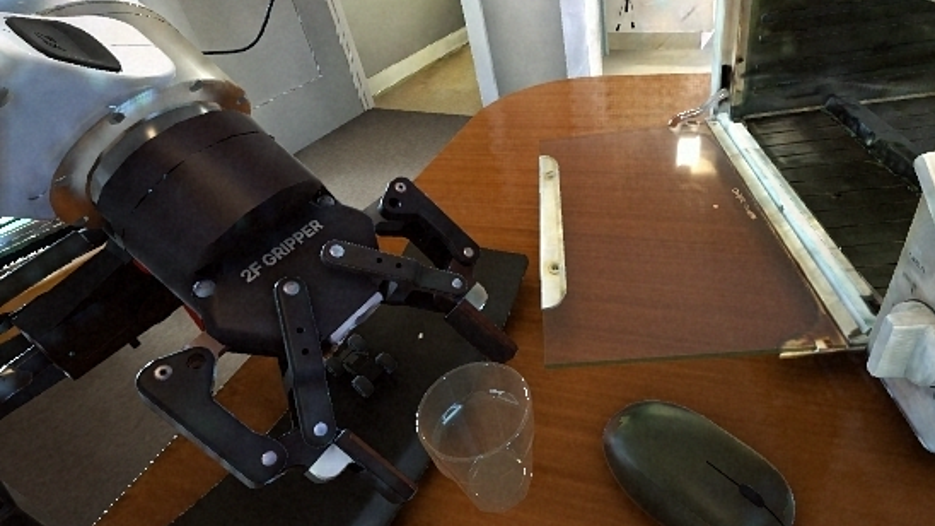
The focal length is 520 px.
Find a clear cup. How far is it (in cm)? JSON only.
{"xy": [488, 456], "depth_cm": 21.2}
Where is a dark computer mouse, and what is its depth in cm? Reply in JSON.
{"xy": [695, 458], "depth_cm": 23.5}
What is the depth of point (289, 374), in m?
0.207
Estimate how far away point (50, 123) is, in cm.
16.9
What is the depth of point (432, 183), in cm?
53.5
